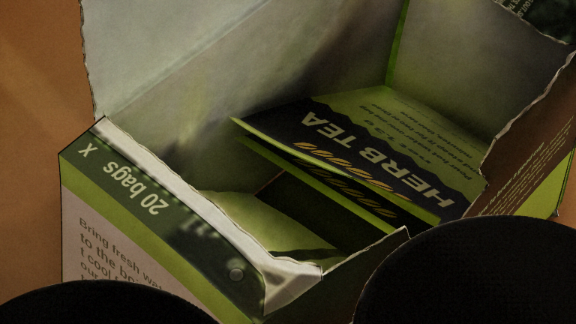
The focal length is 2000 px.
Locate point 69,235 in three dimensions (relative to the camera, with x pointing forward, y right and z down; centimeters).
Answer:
(50.4, -5.5, 1.9)

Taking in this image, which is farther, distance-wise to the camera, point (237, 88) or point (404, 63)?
point (404, 63)

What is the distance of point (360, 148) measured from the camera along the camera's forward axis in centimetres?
54.5

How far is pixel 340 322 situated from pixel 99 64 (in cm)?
8.6

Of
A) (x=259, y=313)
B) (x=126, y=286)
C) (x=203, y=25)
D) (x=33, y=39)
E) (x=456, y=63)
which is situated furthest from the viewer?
(x=33, y=39)

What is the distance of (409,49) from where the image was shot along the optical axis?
58.4cm

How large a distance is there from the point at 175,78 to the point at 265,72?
44mm

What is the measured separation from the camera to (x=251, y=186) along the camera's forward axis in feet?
1.889

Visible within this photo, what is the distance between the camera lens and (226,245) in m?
0.468

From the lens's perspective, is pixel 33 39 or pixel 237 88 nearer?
pixel 237 88

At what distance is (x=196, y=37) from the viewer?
504 millimetres

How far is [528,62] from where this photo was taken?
21.63 inches

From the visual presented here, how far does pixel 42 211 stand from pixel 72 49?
0.064m

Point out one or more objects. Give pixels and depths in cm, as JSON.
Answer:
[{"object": "tea sachet", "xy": [448, 180], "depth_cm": 54.5}]

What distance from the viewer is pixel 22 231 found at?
1.873ft

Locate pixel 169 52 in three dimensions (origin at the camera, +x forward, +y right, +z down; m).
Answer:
(0.498, -0.030, -0.027)

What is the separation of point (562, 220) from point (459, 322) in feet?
1.033

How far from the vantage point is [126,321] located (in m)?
0.268
